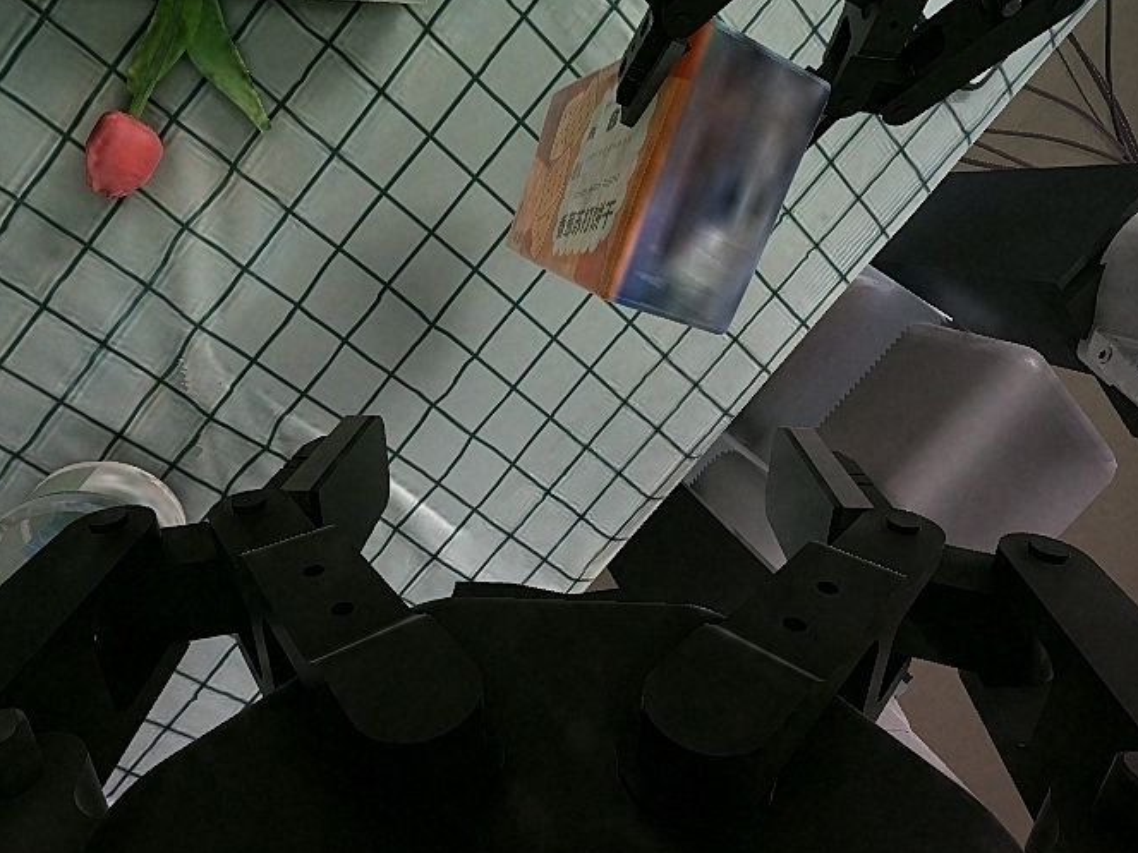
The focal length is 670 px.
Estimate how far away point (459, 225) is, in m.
0.452
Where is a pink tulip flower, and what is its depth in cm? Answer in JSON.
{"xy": [133, 153], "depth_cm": 37.2}
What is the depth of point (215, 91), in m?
0.395
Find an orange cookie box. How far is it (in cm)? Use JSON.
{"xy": [610, 220], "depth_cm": 23.7}
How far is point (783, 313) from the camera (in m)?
0.534
